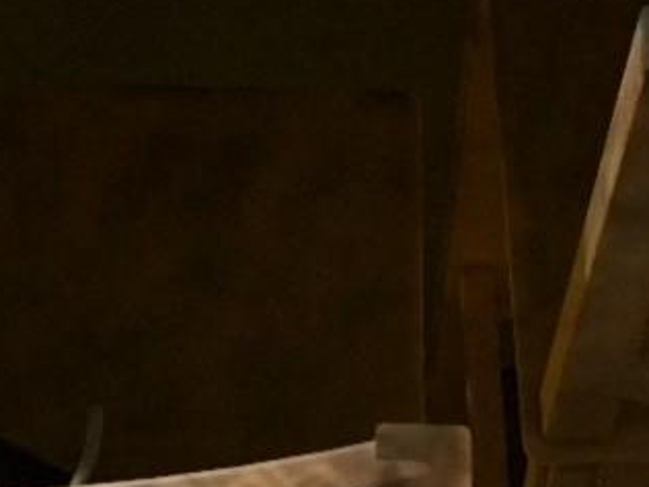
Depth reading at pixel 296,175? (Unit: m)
Around 1.61 m
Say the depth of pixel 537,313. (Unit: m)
Around 1.57 m
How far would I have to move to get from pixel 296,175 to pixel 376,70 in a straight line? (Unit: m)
Around 0.41 m
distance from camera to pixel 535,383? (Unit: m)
Around 1.55 m
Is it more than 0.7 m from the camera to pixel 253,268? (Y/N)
Y
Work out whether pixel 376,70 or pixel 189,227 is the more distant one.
Pixel 376,70
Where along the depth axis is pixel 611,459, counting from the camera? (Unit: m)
Around 1.54 m
